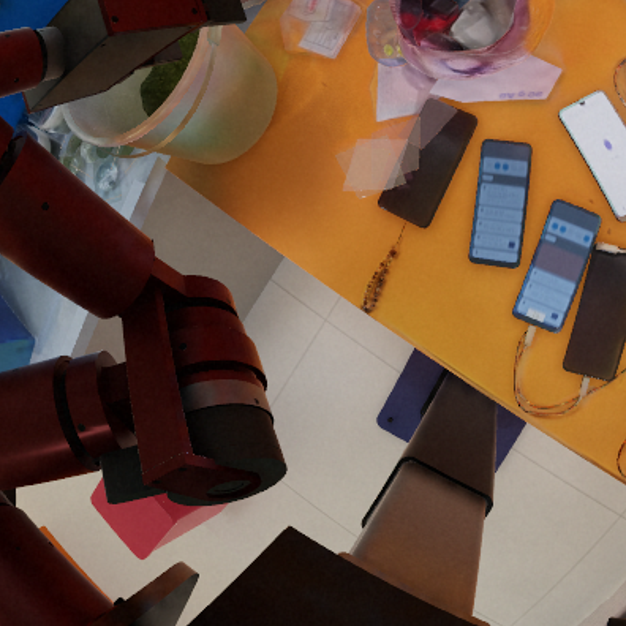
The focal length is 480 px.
Operator: Please tell me the depth of the lit phone at (563, 272) as seen from the camera. Measure in cm.
Robot: 54.2 cm
Operator: What's the z-distance of the clear bag at (304, 33) from the camera? Measure in cm.
Robot: 64.3 cm
Operator: What's the straight distance from the pink plastic bag at (508, 22) over to the clear bag at (304, 33)? Measure in cm.
Robot: 31.3 cm
